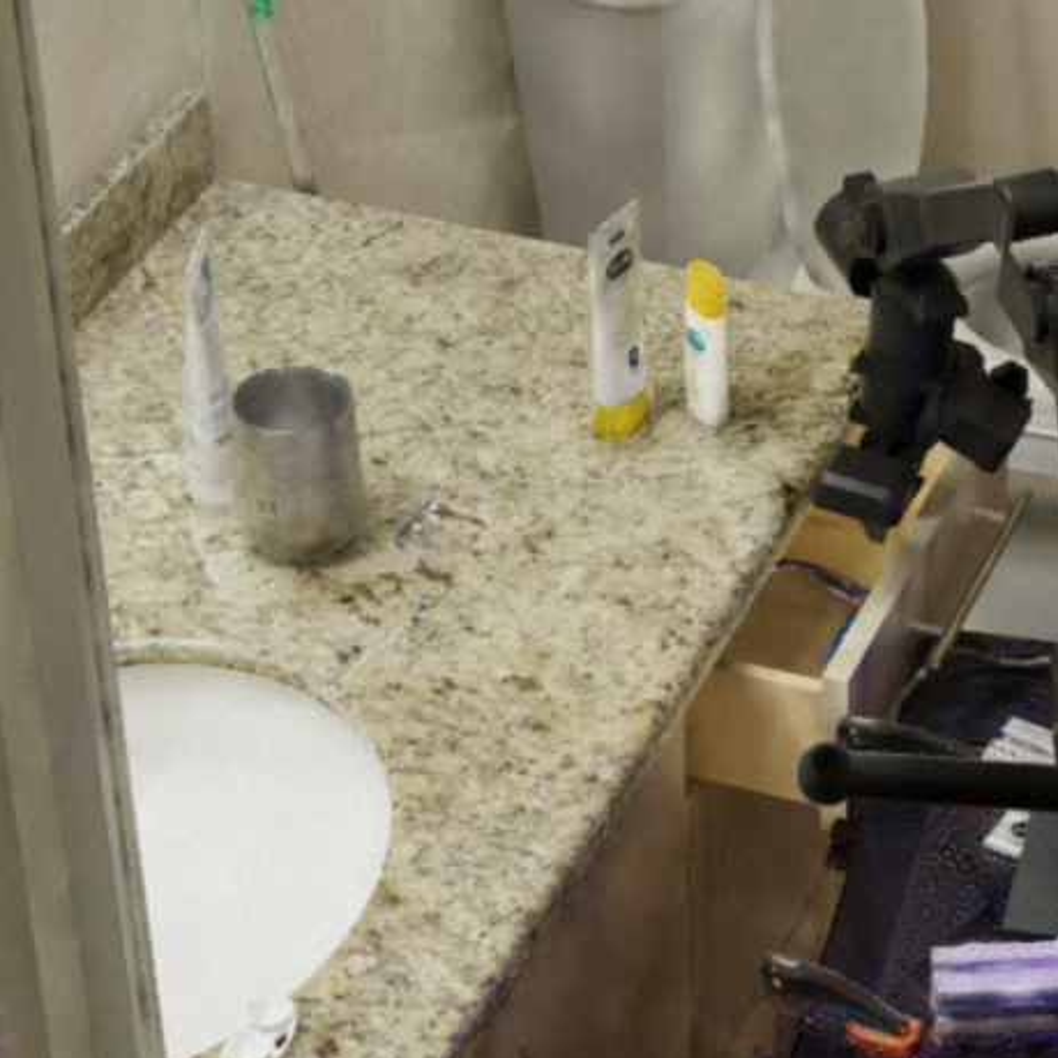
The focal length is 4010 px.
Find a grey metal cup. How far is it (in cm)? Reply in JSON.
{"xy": [314, 434], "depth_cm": 257.8}
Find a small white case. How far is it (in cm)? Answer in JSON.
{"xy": [240, 1052], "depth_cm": 226.1}
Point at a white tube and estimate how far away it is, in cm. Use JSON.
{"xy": [616, 259], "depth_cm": 269.3}
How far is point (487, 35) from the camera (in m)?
3.525
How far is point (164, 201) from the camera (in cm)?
296.4
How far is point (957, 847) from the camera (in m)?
2.568
